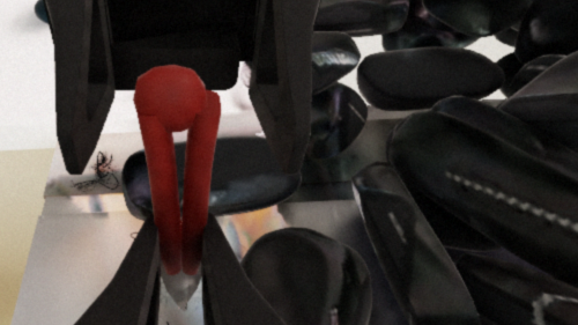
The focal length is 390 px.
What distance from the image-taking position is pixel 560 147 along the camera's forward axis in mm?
325

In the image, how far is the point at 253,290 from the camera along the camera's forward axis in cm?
8.3

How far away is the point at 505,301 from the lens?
11.23 inches

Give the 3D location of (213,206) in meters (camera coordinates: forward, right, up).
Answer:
(0.306, -0.064, -0.034)

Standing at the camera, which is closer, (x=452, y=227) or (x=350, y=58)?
(x=452, y=227)

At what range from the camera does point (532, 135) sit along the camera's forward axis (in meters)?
0.328

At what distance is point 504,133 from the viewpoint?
0.332m

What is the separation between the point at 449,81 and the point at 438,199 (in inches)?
6.26

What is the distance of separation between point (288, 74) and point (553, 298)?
239mm

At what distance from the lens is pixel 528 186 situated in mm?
282

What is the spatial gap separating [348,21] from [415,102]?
12.4cm

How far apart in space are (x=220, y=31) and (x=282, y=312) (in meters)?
0.177

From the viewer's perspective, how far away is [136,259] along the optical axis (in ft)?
0.283

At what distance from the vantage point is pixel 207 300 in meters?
0.106

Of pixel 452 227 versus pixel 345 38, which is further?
pixel 345 38

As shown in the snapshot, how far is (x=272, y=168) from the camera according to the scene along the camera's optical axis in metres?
0.346

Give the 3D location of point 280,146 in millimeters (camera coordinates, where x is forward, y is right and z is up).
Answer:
(104, -4, 4)

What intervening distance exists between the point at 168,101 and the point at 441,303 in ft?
0.786

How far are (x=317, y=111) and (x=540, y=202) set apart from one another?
0.613 ft

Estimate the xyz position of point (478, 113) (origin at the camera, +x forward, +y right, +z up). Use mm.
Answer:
(340, 129, 38)
